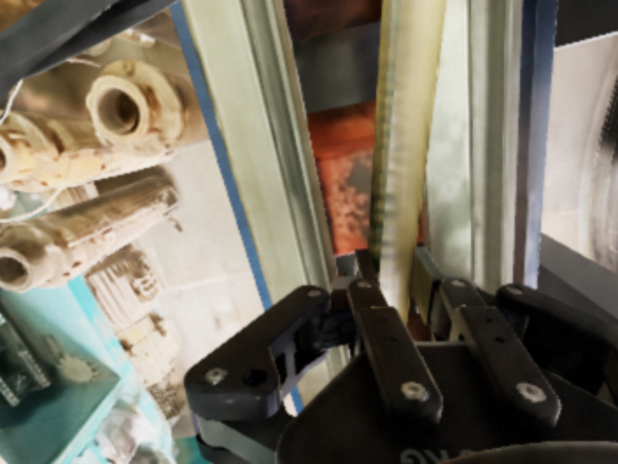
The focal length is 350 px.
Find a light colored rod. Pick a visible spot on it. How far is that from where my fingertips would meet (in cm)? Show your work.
Where the fingertips would meet: pixel (388, 266), depth ≈ 17.3 cm
Light colored rod: pixel (412, 0), depth ≈ 11.4 cm
Ahead = object depth − fingertip depth = 11.4 − 17.3 = -5.9 cm
Right of the fingertips ≈ -0.3 cm
Down from the fingertips ≈ -8.7 cm
Straight-line distance = √(ahead² + right² + down²) = √((-5.9)² + (-0.3)² + (-8.7)²) = 10.5 cm
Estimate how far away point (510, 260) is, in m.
0.357
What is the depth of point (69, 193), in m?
0.995
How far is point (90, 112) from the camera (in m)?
0.452
